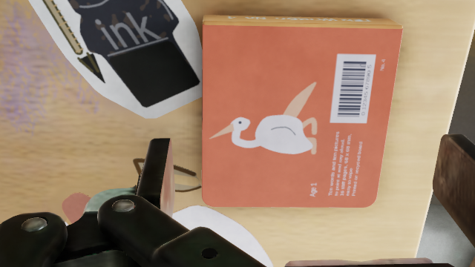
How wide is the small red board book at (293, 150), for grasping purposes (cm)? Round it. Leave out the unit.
7
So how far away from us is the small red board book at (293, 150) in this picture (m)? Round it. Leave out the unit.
0.19
